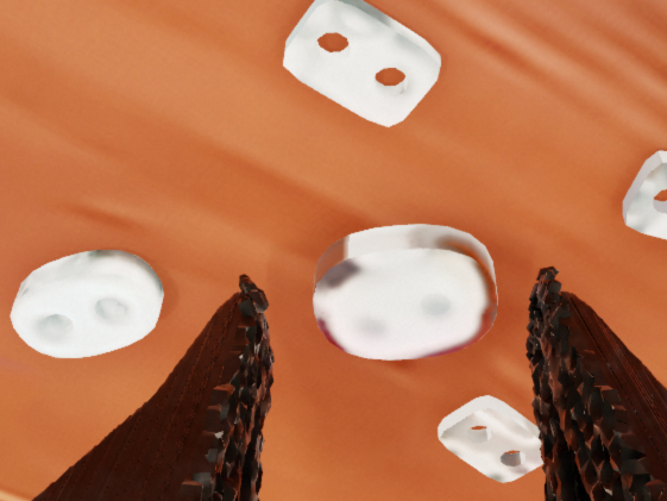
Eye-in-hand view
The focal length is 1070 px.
Prompt: What's the camera depth reading for the white oval component at (362, 286)? Round it.
Response: The white oval component at (362, 286) sits about 15 cm away.

Prompt: Depth estimate for the white oval disc at (49, 313), please. Round it.
Response: It's 16 cm away.

Prompt: I'd like the distance from the camera to the point at (378, 66). Round it.
Response: About 13 cm from the camera.

Prompt: Is it the point at (50, 340) or the point at (203, 348) that's closer to the camera?
Response: I'd say the point at (203, 348).

Prompt: Of the two, the point at (463, 336) and the point at (253, 364), which one is farther back?
Response: The point at (463, 336) is further.

Prompt: dist the white oval disc at (49, 313) to the white oval component at (362, 286)? Round it.
Response: I'd say 5 cm.

Prompt: Let me know the depth of the point at (106, 261). Round it.
Response: It's 15 cm away.

Prompt: Under 9 cm from the camera, the point at (539, 418)? Reply YES or NO.
Response: NO

